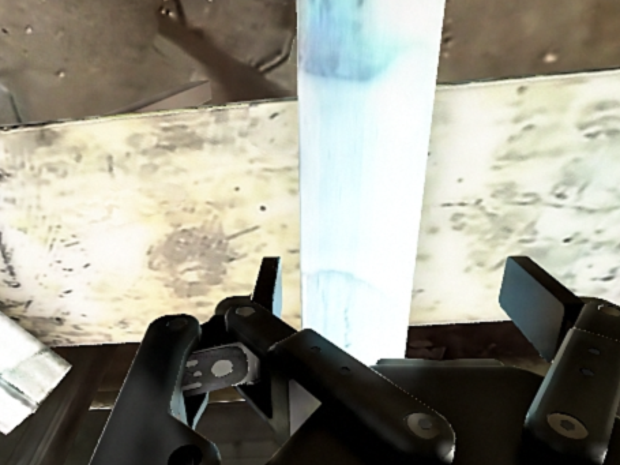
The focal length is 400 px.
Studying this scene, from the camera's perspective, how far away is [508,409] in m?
0.08

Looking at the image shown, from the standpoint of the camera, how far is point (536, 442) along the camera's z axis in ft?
0.23

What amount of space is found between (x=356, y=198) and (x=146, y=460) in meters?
0.20

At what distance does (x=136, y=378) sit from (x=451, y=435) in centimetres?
6.5

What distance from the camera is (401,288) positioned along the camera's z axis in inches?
10.55

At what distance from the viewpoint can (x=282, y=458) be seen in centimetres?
7.0

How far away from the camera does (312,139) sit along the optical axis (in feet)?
0.76

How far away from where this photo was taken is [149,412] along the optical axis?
0.08m

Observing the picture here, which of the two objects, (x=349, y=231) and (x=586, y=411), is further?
(x=349, y=231)

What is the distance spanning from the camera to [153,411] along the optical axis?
0.251 feet

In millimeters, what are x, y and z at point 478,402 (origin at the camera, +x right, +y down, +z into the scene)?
(35, 36, 84)

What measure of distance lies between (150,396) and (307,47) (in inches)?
7.54

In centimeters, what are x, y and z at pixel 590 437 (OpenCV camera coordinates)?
(4.7, 3.4, 6.8)

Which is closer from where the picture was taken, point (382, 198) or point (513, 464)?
point (513, 464)

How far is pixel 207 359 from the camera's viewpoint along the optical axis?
4.15 inches

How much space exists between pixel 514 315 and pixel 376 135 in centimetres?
12.5

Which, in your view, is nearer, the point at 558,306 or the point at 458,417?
the point at 458,417
